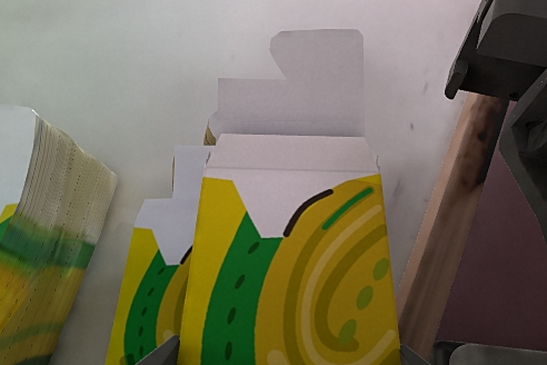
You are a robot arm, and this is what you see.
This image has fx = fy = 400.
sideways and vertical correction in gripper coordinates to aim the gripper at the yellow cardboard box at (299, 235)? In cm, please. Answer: right by 0.3; up by 2.8
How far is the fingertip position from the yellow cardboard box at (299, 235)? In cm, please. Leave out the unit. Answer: 3.3
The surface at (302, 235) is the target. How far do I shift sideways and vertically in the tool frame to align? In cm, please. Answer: right by 0.4; up by 2.8
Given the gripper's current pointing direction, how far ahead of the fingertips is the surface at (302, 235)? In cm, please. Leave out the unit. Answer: 1.8
